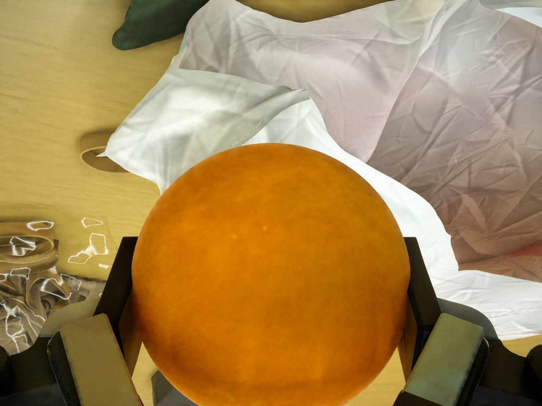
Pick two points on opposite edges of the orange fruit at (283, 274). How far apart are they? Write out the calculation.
Actual size: about 6.6 cm
Edges: (131, 274), (410, 274)
Size in the image = 410 - 131 = 279 px
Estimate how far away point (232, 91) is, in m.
0.255
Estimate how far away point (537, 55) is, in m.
0.408
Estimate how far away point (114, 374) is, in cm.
11.8
